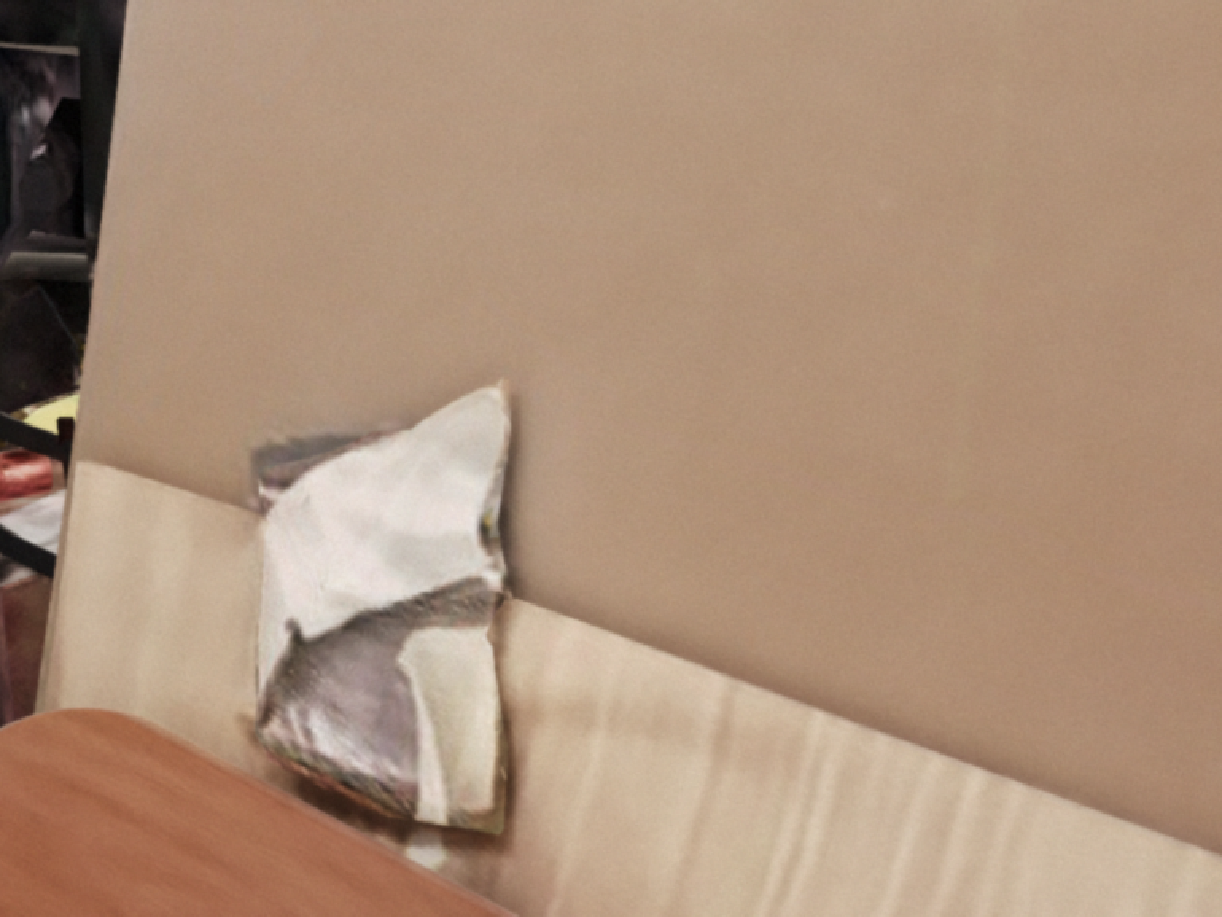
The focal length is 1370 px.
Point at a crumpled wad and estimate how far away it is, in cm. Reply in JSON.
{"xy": [374, 521], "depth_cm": 18.9}
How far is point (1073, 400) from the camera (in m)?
0.14
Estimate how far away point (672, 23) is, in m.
0.17
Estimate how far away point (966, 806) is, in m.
0.14
